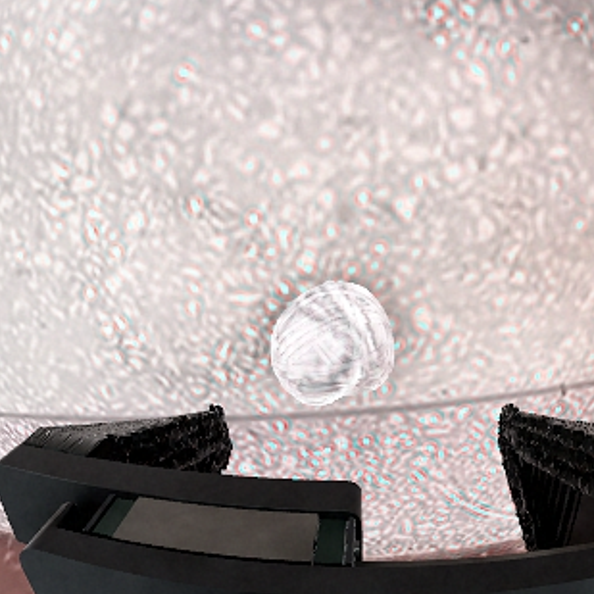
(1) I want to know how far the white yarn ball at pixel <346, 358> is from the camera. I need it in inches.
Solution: 10.1
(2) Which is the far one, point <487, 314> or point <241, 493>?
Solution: point <487, 314>
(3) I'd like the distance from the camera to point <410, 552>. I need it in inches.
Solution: 17.0
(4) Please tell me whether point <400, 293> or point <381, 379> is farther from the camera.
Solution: point <400, 293>
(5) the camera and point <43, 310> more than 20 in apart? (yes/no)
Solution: No
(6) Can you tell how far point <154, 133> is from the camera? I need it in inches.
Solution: 11.2
